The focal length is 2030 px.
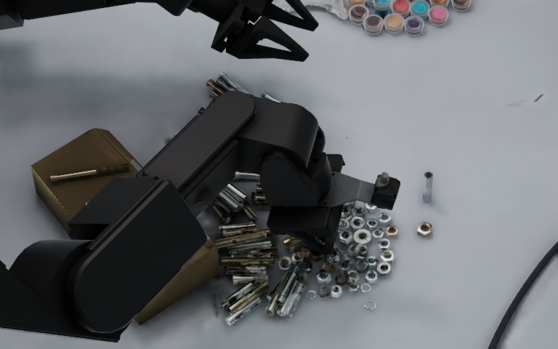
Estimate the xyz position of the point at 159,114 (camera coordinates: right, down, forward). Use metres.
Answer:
(-0.141, -0.071, 2.393)

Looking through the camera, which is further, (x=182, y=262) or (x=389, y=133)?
(x=389, y=133)

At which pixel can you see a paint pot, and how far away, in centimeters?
(423,6), 246.2 centimeters

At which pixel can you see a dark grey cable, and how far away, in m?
(502, 323), 2.201 m

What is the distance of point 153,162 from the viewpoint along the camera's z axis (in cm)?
204.6

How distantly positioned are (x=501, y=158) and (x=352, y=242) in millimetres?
208

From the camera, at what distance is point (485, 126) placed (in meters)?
2.372

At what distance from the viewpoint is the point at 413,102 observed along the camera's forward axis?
2.395m

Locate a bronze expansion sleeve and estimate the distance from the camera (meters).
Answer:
(240, 241), 2.256 meters

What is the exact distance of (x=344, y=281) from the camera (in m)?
2.240

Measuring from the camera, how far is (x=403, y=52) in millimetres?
2441

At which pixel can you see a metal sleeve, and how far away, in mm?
[293, 305], 2220 mm

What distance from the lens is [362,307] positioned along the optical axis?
2227mm

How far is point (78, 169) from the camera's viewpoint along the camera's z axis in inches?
89.74

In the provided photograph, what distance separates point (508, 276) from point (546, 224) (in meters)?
0.084

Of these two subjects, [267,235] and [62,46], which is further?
[62,46]

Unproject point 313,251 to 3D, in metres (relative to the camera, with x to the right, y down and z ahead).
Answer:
(0.038, 0.085, 2.263)

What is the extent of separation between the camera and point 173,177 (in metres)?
2.036

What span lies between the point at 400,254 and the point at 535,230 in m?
0.155

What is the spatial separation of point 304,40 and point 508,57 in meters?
0.246

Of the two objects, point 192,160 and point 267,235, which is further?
point 267,235
